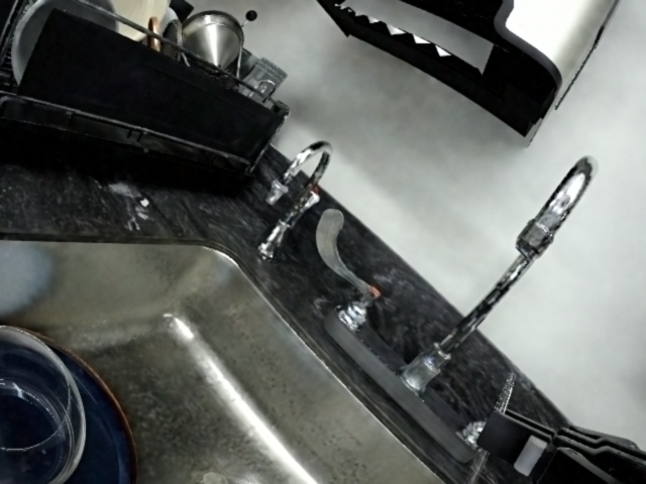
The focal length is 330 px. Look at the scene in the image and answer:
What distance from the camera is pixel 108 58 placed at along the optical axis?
0.767ft

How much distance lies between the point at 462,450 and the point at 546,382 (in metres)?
0.145

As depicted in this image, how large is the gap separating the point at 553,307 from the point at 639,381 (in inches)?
6.98

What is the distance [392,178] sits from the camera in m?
0.433

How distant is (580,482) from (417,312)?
0.327 meters

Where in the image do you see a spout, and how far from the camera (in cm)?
(551, 218), 16.7 cm

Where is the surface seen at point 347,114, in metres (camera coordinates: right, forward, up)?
(0.036, 0.464, 0.187)

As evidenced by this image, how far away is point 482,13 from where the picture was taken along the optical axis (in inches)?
8.65

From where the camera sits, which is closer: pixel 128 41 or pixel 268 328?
pixel 128 41

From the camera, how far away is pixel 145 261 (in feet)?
1.041

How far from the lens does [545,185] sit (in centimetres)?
34.0

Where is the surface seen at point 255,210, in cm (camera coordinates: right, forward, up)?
(-10.7, 52.3, 5.1)

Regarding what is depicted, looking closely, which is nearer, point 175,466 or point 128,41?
point 128,41

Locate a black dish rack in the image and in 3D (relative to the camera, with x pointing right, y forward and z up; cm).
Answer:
[70, 96], at (-23.7, 22.8, 13.7)

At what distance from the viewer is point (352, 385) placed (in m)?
0.314

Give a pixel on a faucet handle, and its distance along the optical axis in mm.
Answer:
(326, 235), 381 mm

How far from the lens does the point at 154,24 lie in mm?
280

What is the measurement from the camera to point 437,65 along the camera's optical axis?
35.3cm

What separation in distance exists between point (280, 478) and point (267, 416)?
0.255 feet

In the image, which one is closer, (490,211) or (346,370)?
(346,370)

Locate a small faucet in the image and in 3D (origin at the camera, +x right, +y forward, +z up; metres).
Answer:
(275,245), at (-0.060, 0.418, -0.004)
